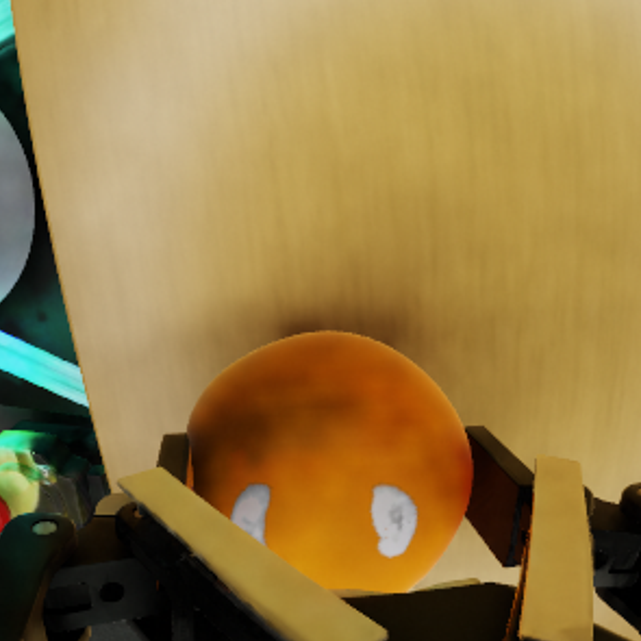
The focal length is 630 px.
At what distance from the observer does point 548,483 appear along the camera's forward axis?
0.364ft

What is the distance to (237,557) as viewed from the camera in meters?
0.086

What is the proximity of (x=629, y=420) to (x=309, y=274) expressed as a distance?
119 mm

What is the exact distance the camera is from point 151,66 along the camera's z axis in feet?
0.570

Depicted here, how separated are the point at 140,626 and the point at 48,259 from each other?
257 mm

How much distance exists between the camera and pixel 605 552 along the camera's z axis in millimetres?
120

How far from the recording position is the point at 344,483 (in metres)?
0.133

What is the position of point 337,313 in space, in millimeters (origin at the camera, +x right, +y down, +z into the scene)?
(5, -2, 193)

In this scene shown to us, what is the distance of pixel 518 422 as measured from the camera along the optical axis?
199 millimetres

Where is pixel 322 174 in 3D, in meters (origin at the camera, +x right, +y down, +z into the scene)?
(0.001, -0.042, 0.180)

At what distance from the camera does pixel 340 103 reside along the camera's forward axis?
17.3 centimetres

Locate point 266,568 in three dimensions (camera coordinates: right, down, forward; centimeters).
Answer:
(-0.7, 3.5, 8.4)

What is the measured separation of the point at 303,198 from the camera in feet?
0.601

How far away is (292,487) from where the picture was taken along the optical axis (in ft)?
0.436

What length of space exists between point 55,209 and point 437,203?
122 mm

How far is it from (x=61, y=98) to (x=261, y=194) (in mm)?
72

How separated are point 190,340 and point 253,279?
3.0cm

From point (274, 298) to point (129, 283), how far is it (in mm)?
48
